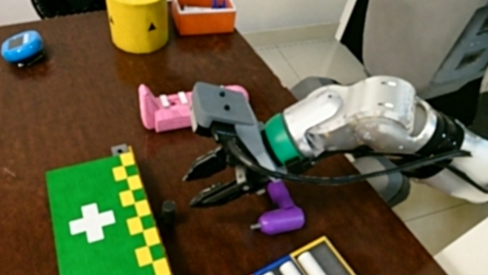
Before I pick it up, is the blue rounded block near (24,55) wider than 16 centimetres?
no

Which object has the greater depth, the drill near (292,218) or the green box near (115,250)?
the drill

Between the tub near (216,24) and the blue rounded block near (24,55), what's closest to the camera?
the blue rounded block

